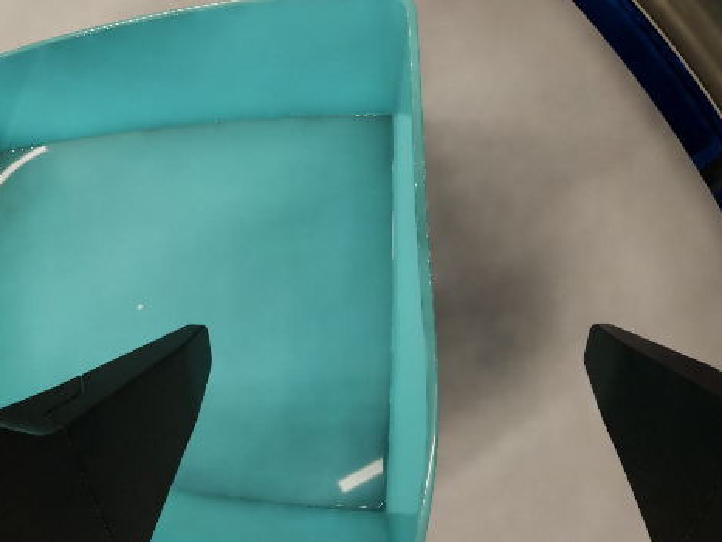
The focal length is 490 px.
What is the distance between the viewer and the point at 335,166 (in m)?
0.254

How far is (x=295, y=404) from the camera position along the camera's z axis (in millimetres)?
240

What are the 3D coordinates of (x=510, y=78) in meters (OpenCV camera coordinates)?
(0.085, -0.107, 0.255)

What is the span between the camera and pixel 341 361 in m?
0.241

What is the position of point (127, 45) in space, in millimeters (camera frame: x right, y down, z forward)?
(-105, -102, 190)

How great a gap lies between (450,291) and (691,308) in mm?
138

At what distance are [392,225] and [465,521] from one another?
0.514 feet

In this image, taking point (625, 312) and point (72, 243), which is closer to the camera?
point (625, 312)

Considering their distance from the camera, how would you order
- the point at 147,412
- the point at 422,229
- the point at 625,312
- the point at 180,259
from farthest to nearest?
1. the point at 180,259
2. the point at 625,312
3. the point at 422,229
4. the point at 147,412

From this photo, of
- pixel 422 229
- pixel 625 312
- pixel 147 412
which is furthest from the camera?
pixel 625 312

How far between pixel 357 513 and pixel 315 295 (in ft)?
0.372

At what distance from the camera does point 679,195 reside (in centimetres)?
23.7

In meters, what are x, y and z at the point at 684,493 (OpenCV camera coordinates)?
(0.057, 0.038, 0.067)

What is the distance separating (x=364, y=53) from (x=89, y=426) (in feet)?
0.626

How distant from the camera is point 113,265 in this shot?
10.17 inches

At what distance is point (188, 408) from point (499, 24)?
0.879 feet

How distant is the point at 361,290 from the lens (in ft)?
0.804

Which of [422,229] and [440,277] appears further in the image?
[440,277]

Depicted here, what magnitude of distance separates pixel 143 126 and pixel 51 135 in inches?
2.78

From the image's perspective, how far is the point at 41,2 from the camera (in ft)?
0.986

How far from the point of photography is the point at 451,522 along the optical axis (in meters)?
0.228

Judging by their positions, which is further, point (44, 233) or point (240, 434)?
point (44, 233)

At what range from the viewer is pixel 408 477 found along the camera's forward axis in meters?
0.168
